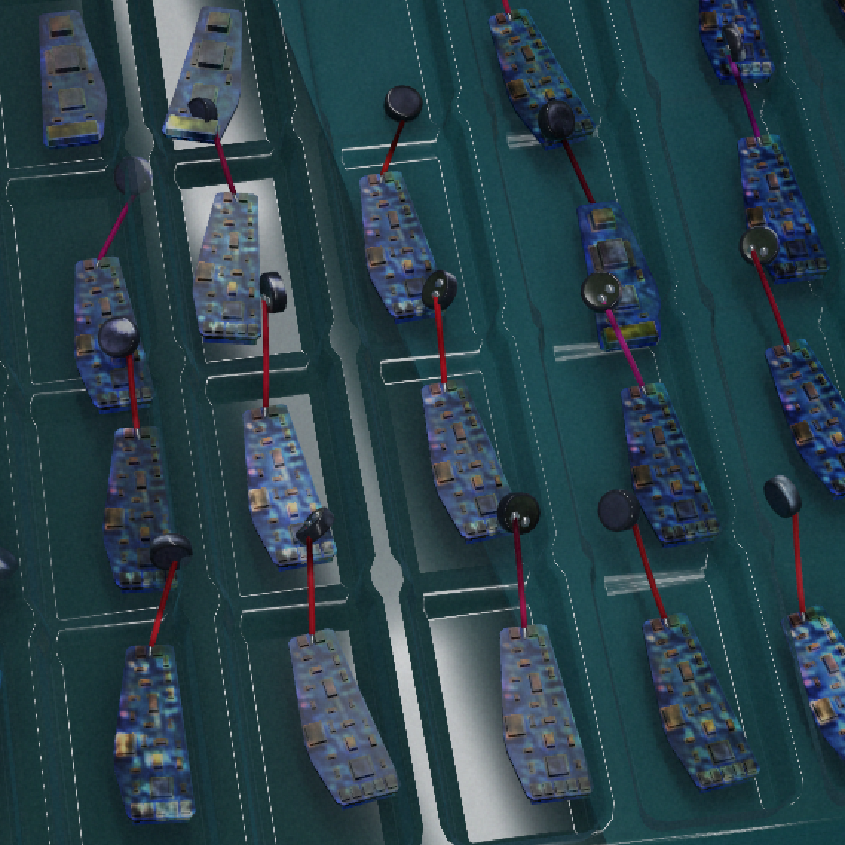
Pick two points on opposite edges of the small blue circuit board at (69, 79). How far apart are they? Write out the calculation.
True size ≈ 1.0 cm
Opposite edges: (41, 80), (102, 78)
Size in the image = √((102 - 41)² + (80 - 78)²) = 61 px
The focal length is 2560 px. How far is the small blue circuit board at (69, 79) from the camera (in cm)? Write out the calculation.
Distance from the camera = focal length × true size / size in the image = 2560 × 1.0 / 61 = 42.0 cm
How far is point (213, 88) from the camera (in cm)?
43.9
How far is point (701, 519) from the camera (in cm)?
40.1
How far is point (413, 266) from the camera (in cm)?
42.2
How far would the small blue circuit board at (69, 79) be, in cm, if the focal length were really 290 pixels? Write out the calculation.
Distance from the camera = focal length × true size / size in the image = 290 × 1.0 / 61 = 4.8 cm
